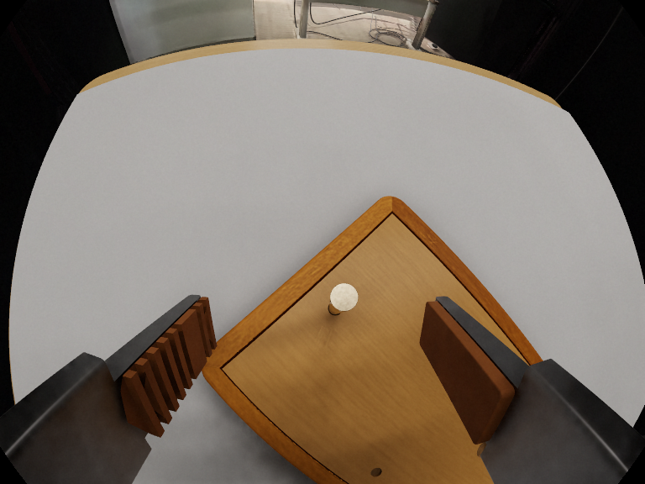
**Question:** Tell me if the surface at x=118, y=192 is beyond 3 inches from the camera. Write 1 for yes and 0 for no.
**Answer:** 1

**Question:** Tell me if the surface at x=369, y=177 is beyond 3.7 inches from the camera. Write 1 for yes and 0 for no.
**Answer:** 1

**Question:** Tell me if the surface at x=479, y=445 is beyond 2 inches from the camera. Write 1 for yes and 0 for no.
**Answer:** 1

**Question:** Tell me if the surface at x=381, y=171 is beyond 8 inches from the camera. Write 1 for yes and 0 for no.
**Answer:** 0

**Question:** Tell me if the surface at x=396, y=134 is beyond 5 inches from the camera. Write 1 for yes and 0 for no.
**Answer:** 1

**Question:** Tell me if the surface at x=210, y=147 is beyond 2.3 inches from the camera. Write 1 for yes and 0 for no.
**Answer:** 1

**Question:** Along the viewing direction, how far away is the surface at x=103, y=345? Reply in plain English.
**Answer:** From the viewpoint of this photo, the surface at x=103, y=345 is 3.9 inches away.

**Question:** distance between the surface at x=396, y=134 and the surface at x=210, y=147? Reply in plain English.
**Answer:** A string stretched from the surface at x=396, y=134 to the surface at x=210, y=147 would measure 5.0 inches.

